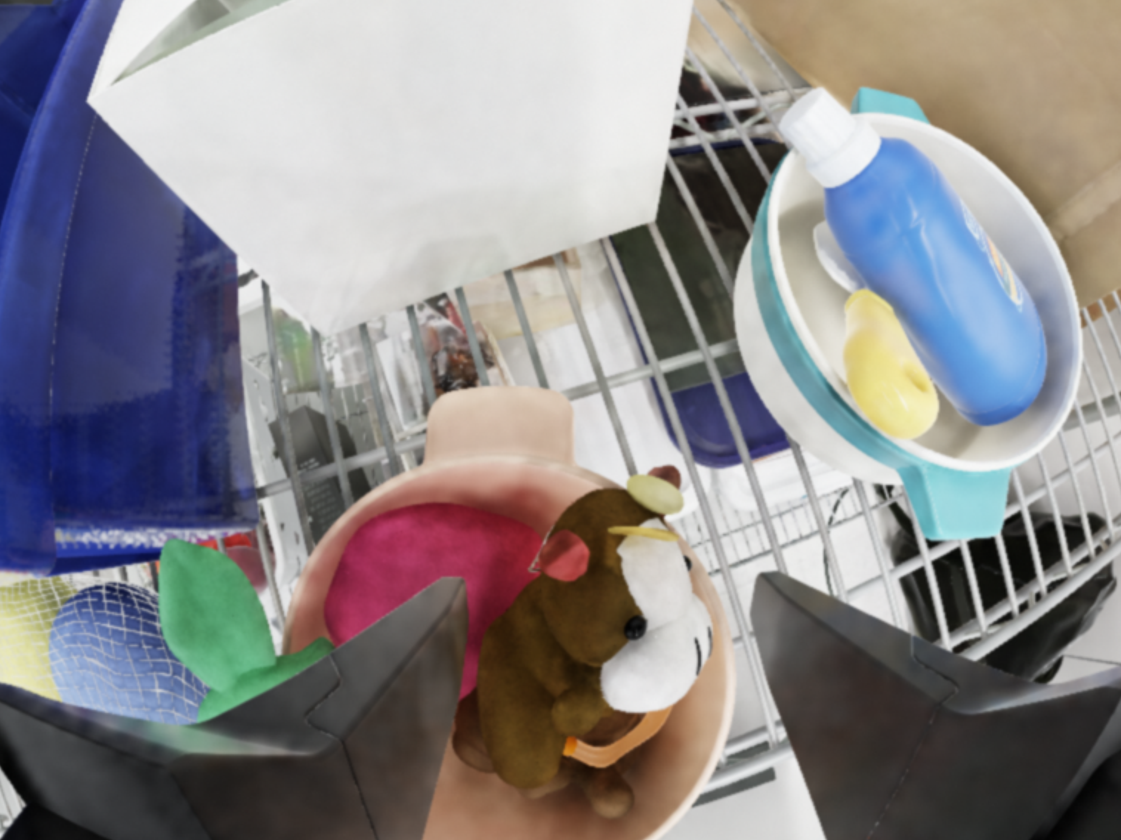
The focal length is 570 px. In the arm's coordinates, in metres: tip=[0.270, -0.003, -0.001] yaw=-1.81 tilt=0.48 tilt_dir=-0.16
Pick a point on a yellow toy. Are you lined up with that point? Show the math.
Yellow toy: pixel (901, 400)
Where the gripper would land: (611, 601)
Error right in the picture ~ 0.068 m
Error up in the picture ~ 0.041 m
Picture right, in the arm's axes = (cos(yaw), sin(yaw)) = (cos(-1.81), sin(-1.81)) = (-0.237, -0.972)
Picture up, in the arm's axes = (-sin(yaw), cos(yaw)) = (0.972, -0.237)
Move = error right * picture right + error up * picture up = 0.068 * (-0.237, -0.972) + 0.041 * (0.972, -0.237) = (0.024, -0.076) m
New position = tip + move = (0.270, -0.003) + (0.024, -0.076) = (0.294, -0.079) m
Length of the move = sqrt(0.024**2 + (-0.076)**2) = 0.080 m
Lined up (within 0.02 m)? 0.080 >= 0.02, so no
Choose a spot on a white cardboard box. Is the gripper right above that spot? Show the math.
White cardboard box: pixel (534, 22)
Where the gripper would land: (611, 601)
Error right in the picture ~ -0.014 m
Error up in the picture ~ 0.118 m
Picture right, in the arm's axes = (cos(yaw), sin(yaw)) = (cos(-1.81), sin(-1.81)) = (-0.237, -0.972)
Picture up, in the arm's axes = (-sin(yaw), cos(yaw)) = (0.972, -0.237)
Move = error right * picture right + error up * picture up = -0.014 * (-0.237, -0.972) + 0.118 * (0.972, -0.237) = (0.118, -0.014) m
New position = tip + move = (0.270, -0.003) + (0.118, -0.014) = (0.388, -0.017) m
Length of the move = sqrt(0.118**2 + (-0.014)**2) = 0.119 m
Lined up (within 0.02 m)? 0.119 >= 0.02, so no
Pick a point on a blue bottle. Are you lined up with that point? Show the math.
Blue bottle: pixel (889, 192)
Where the gripper would land: (611, 601)
Error right in the picture ~ 0.081 m
Error up in the picture ~ 0.102 m
Picture right, in the arm's axes = (cos(yaw), sin(yaw)) = (cos(-1.81), sin(-1.81)) = (-0.237, -0.972)
Picture up, in the arm's axes = (-sin(yaw), cos(yaw)) = (0.972, -0.237)
Move = error right * picture right + error up * picture up = 0.081 * (-0.237, -0.972) + 0.102 * (0.972, -0.237) = (0.080, -0.103) m
New position = tip + move = (0.270, -0.003) + (0.080, -0.103) = (0.350, -0.106) m
Length of the move = sqrt(0.080**2 + (-0.103)**2) = 0.130 m
Lined up (within 0.02 m)? 0.130 >= 0.02, so no
